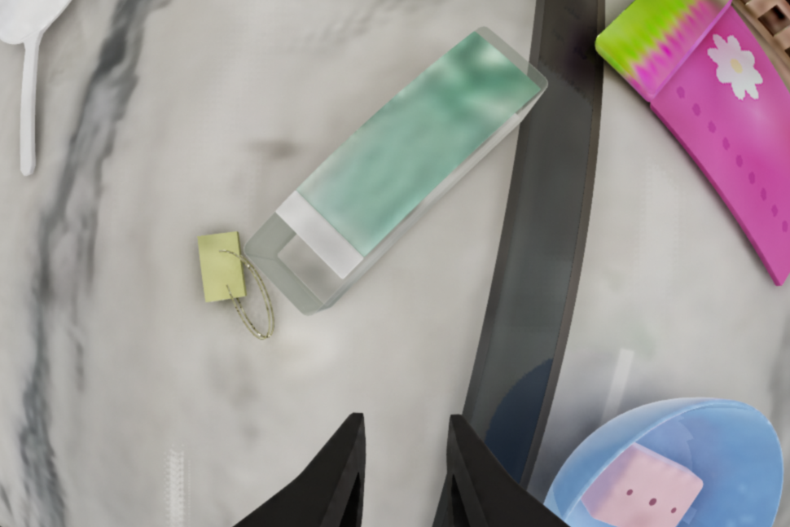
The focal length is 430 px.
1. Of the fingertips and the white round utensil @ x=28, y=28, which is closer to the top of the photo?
The white round utensil @ x=28, y=28 is closer to the top edge than the fingertips.
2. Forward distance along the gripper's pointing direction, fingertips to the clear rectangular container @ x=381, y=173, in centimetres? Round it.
9cm ahead.
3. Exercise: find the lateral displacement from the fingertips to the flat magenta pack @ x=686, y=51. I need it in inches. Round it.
Roughly 7in right for the flat magenta pack @ x=686, y=51.
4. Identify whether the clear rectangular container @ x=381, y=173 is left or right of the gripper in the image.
It's left for the clear rectangular container @ x=381, y=173.
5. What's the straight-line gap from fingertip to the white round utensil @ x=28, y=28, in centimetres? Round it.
I estimate 40cm.
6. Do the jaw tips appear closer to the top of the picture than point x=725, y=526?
Yep.
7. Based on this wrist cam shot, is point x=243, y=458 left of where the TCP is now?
yep
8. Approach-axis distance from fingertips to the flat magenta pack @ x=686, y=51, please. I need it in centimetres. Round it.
17cm in the pointing direction.
